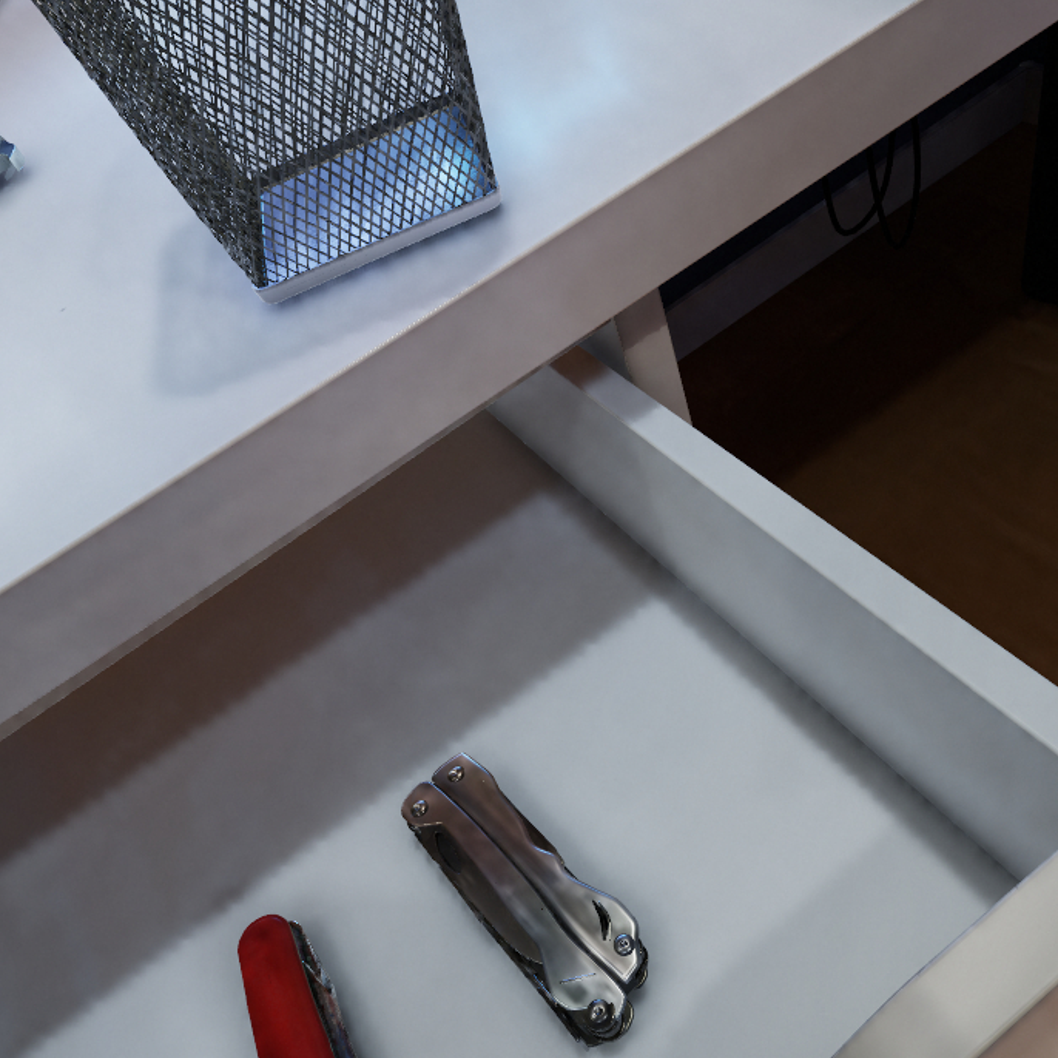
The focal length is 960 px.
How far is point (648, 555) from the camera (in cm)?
36.1
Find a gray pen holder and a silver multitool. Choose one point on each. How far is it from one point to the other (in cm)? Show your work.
Gray pen holder: pixel (336, 208), depth ≈ 28.2 cm
Silver multitool: pixel (605, 961), depth ≈ 25.8 cm
Difference in the image plane ≈ 22.5 cm
Depth difference = 28.2 - 25.8 = 2.4 cm
Straight-line distance = √(difference in the image plane² + depth difference²) = √(22.5² + 2.4²) = 22.6 cm
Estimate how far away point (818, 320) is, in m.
1.31
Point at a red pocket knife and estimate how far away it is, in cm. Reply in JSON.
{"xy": [293, 987], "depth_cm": 28.0}
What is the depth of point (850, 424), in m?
1.18
